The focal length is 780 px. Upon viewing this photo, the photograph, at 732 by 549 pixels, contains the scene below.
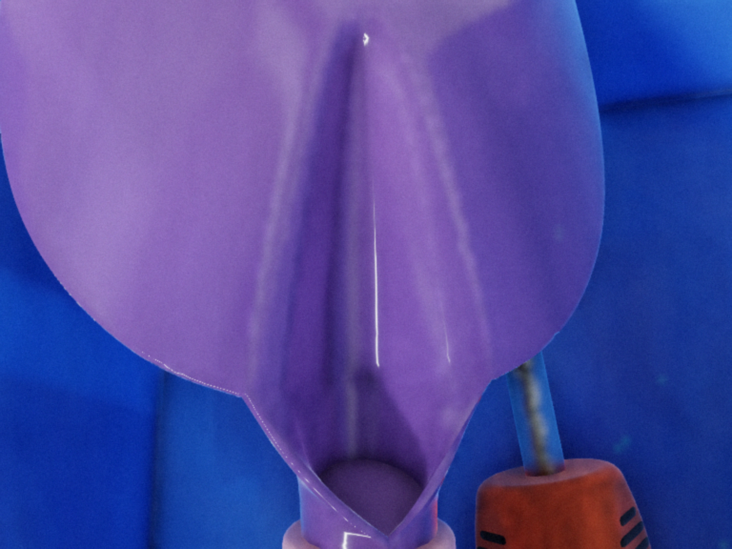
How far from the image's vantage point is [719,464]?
12.9 centimetres

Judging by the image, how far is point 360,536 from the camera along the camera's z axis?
71 mm

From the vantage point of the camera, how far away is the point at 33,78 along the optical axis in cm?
7.8

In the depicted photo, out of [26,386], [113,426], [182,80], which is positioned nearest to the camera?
[182,80]

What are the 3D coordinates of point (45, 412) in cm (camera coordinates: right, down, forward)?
(-5.0, 2.1, 12.2)

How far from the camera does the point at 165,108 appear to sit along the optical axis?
0.242 feet

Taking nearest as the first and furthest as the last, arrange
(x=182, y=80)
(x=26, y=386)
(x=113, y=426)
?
(x=182, y=80)
(x=26, y=386)
(x=113, y=426)

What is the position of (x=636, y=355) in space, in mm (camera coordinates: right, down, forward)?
(47, 14, 137)

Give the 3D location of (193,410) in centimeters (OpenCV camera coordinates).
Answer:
(-3.4, 2.7, 15.4)

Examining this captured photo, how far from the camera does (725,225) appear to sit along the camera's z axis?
5.54 inches

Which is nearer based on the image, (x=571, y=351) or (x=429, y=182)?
(x=429, y=182)

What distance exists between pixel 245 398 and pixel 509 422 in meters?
0.078

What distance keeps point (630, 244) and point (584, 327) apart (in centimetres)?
1.8

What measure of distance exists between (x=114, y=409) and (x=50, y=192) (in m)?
0.075

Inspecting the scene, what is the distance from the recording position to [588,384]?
138 mm

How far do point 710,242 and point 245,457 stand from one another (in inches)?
3.71

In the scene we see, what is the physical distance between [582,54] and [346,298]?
4.5cm

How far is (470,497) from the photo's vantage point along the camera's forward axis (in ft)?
0.448

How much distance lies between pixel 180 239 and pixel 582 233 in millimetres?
45

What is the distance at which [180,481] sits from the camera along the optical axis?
15.0cm

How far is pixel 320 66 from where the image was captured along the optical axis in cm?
7.4

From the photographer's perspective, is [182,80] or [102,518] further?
[102,518]
